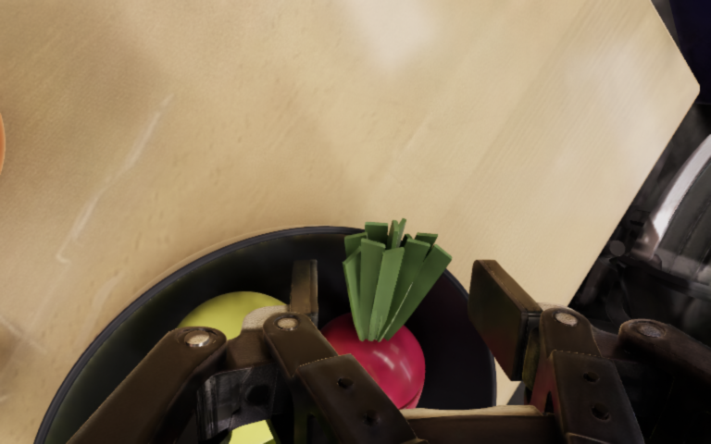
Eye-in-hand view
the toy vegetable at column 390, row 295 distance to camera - 6 inches
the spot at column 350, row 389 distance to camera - 3 inches
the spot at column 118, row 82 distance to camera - 7 inches
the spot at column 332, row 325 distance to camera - 8 inches
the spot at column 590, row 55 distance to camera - 11 inches
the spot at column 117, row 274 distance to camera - 8 inches
